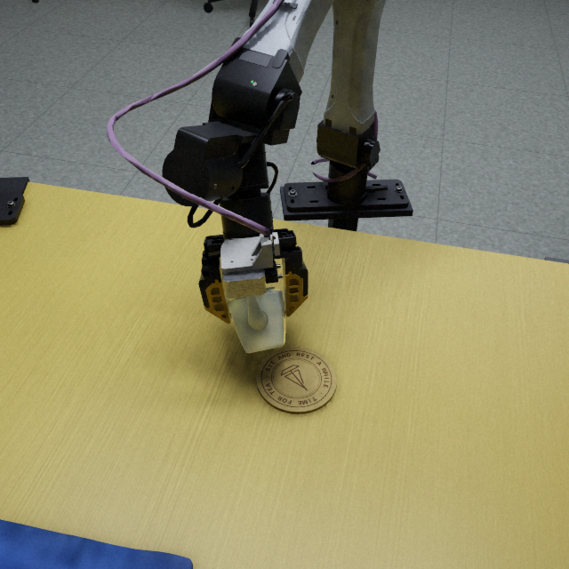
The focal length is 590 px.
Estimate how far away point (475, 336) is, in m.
0.764
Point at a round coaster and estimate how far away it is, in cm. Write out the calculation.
Position in the image: (308, 380)
Opposite edges: (256, 380), (336, 380)
Size in the image = 336 - 256 = 80 px
Real size ≈ 9.6 cm
Depth = focal length × real size / size in the image = 590 × 9.6 / 80 = 70.8 cm
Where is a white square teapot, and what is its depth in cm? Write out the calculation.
Position in the image: (267, 322)
Opposite edges: (234, 325), (285, 315)
Size in the image = √((285 - 234)² + (325 - 315)²) = 52 px
Real size ≈ 5.9 cm
Depth = focal length × real size / size in the image = 590 × 5.9 / 52 = 66.9 cm
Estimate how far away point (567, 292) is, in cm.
82.4
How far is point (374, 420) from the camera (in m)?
0.672
